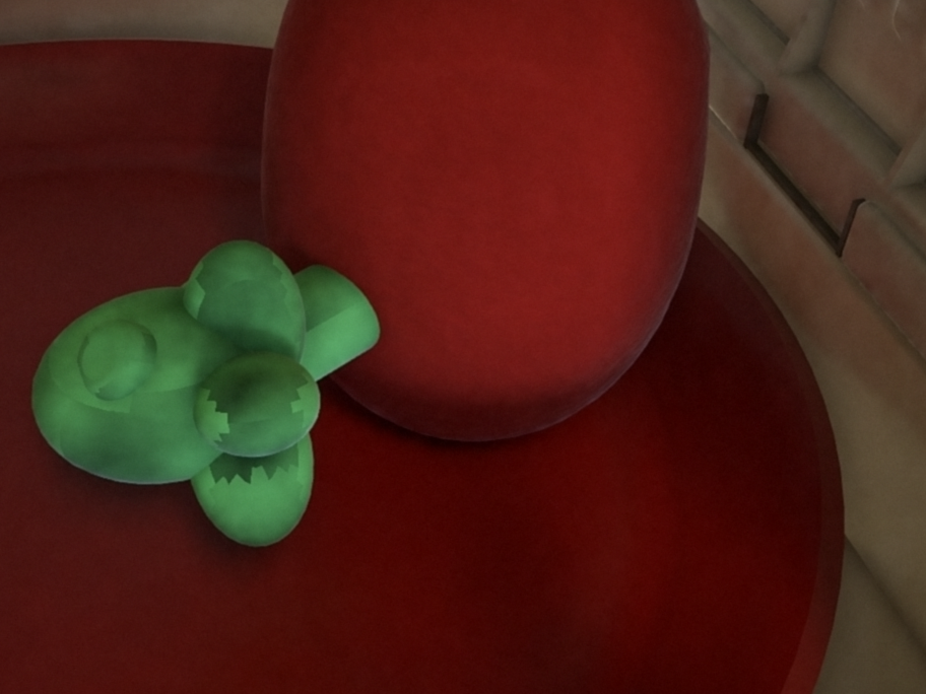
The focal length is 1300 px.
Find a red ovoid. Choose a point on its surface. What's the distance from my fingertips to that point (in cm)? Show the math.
Where the fingertips would meet: pixel (367, 467), depth ~ 10.5 cm
Red ovoid: pixel (522, 113), depth ~ 17.9 cm
Ahead = object depth - fingertip depth = 17.9 - 10.5 = 7.4 cm
Right of the fingertips ~ 2.0 cm
Down from the fingertips ~ -3.5 cm
Total distance = sqrt(ahead**2 + right**2 + down**2) = sqrt(7.4**2 + 2.0**2 + (-3.5)**2) = 8.4 cm
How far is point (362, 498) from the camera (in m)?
0.225
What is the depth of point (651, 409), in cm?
24.3
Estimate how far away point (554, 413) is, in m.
0.218
